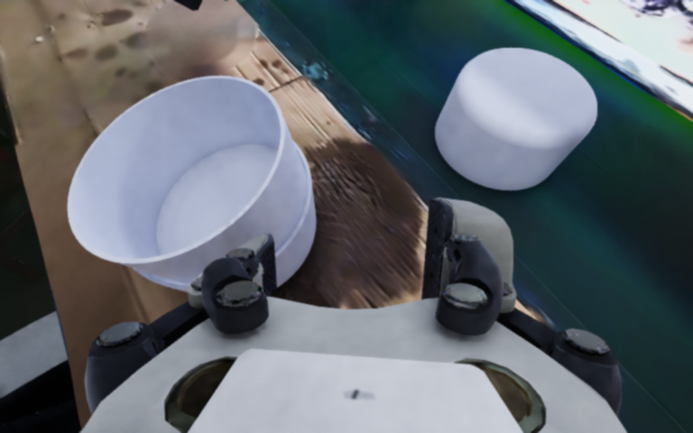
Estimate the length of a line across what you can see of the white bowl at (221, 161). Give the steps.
Actual size ≈ 15.7 cm
Edges: (70, 226), (293, 142)
Size in the image = √((293 - 70)² + (226 - 142)²) = 238 px
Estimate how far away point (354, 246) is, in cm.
32.1
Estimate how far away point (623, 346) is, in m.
0.291
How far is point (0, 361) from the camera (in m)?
0.613
